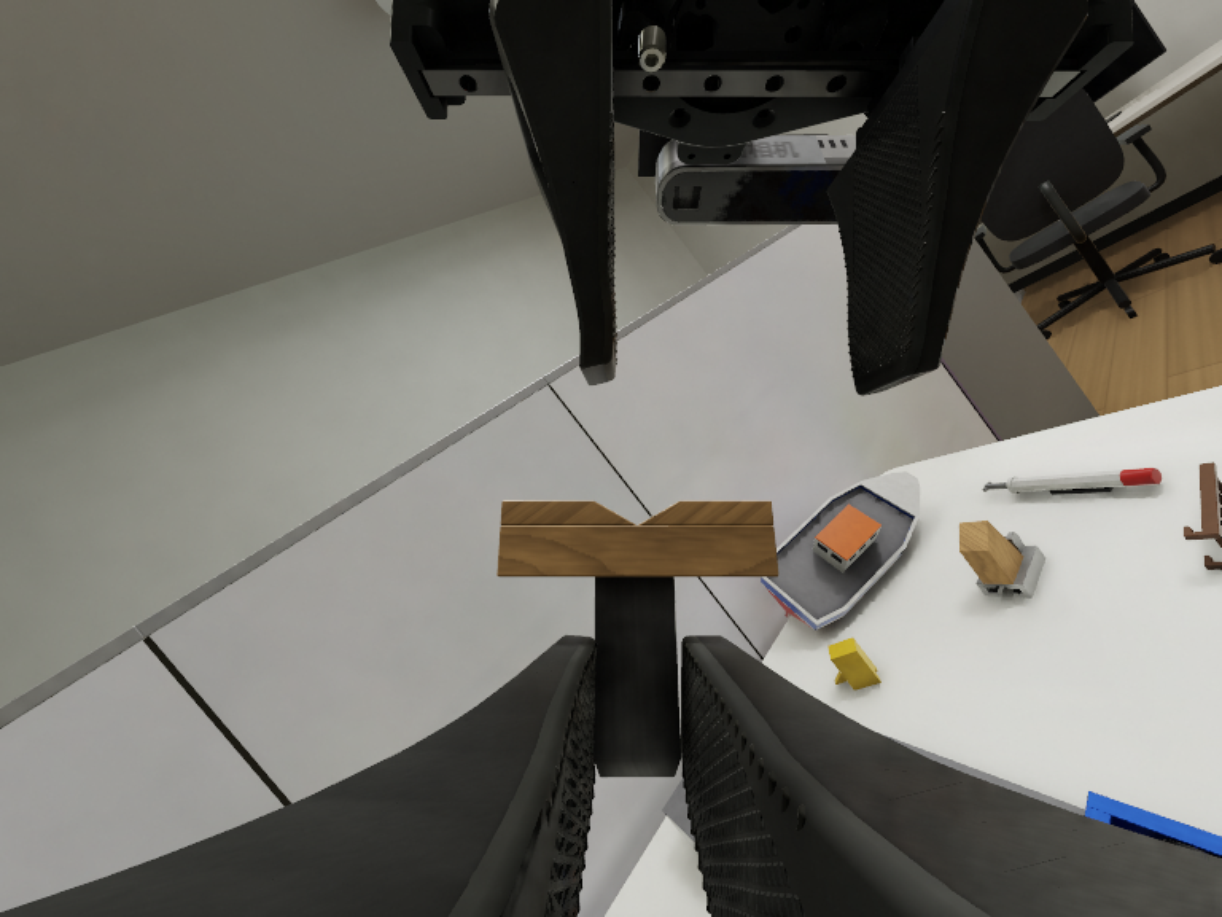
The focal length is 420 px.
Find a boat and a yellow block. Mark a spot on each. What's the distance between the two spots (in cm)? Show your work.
Boat: pixel (874, 532), depth ≈ 46.9 cm
Yellow block: pixel (855, 664), depth ≈ 37.8 cm
Offset in the image plane ≈ 12.7 cm
Depth offset = 46.9 - 37.8 = 9.1 cm
Distance = √(offset in the image plane² + depth offset²) = √(12.7² + 9.1²) = 15.6 cm
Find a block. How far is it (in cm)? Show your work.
Location: (632, 586)
Edge pixels: (637, 525), (637, 776)
Span in the image = 776 - 525 = 251 px
Physical span ≈ 4.0 cm
Distance = focal length × physical span / span in the image = 420 × 4.0 / 251 = 6.7 cm
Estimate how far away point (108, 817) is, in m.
0.28
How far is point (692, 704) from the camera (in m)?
0.06
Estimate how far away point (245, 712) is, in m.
0.32
